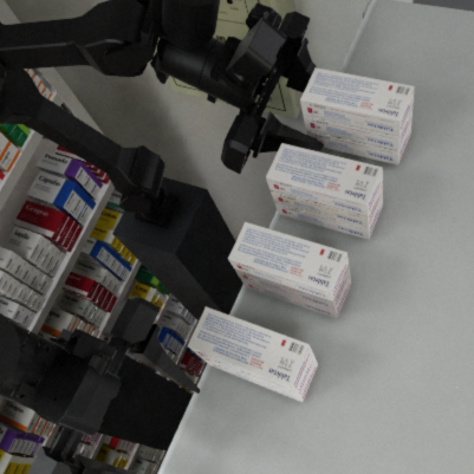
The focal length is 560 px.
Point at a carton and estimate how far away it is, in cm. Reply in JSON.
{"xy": [331, 92], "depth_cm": 58.6}
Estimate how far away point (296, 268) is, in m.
0.53
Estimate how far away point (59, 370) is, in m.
0.43
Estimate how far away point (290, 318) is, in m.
0.60
